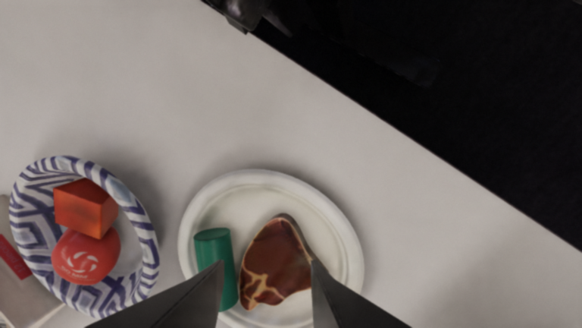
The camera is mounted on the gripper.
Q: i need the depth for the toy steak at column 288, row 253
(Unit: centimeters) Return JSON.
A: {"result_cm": 21.8}
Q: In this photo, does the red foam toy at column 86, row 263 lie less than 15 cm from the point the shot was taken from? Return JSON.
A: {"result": false}
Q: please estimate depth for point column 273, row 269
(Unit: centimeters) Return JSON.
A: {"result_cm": 22.4}
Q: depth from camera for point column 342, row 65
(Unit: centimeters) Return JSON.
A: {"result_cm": 89.1}
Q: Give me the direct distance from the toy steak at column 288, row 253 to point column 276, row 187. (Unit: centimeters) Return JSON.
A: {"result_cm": 5.6}
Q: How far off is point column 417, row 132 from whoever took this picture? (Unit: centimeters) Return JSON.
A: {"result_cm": 88.5}
